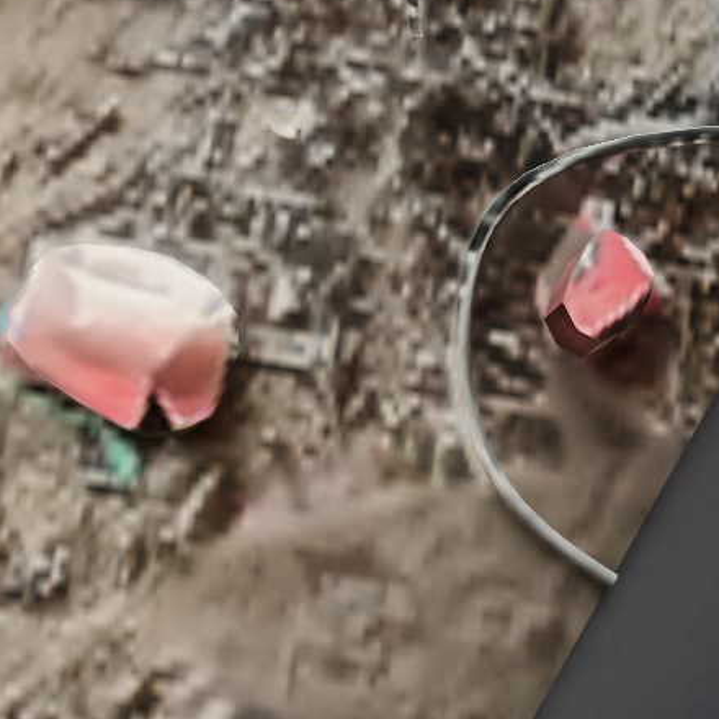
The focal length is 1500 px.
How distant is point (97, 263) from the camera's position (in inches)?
18.37

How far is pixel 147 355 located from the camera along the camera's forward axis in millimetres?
455

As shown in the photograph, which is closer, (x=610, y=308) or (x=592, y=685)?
(x=592, y=685)

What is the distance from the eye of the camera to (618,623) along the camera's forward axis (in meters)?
0.432

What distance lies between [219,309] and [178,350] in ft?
0.062

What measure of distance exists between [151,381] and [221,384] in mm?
21

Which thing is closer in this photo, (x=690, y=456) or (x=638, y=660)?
(x=638, y=660)

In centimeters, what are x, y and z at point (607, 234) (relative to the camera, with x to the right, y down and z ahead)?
(7.7, -3.9, 47.3)

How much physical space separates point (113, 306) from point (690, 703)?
8.47 inches

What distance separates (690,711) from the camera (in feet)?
1.093

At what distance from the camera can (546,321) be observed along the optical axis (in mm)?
484

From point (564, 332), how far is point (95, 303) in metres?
0.146

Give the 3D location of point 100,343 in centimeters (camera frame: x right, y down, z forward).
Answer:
(-7.9, -0.5, 45.6)

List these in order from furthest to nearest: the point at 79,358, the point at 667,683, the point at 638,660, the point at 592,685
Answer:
1. the point at 79,358
2. the point at 592,685
3. the point at 638,660
4. the point at 667,683

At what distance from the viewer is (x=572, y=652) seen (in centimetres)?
46.0

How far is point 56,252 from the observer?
1.538 feet

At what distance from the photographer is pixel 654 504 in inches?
18.75
